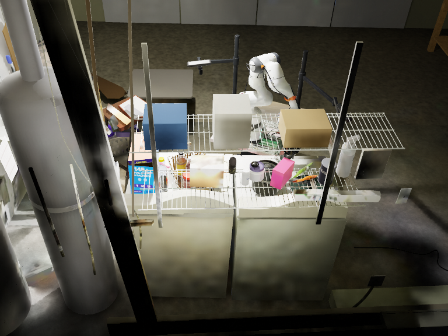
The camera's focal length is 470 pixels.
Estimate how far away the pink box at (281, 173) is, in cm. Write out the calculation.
Real span ≈ 17.4 cm
Edge pixels: (276, 187), (287, 158)
Apparent span = √((287 - 276)² + (187 - 158)²) = 31 px
Depth = focal length · real span / apparent span = 470 · 17.4 / 31 = 263.8 cm
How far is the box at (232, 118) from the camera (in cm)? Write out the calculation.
Real span ≈ 25.9 cm
Edge pixels: (232, 94), (232, 148)
Apparent span = 148 - 94 = 54 px
Depth = focal length · real span / apparent span = 470 · 25.9 / 54 = 225.4 cm
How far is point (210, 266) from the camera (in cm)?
317.8
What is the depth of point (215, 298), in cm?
345.5
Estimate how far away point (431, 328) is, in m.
3.112
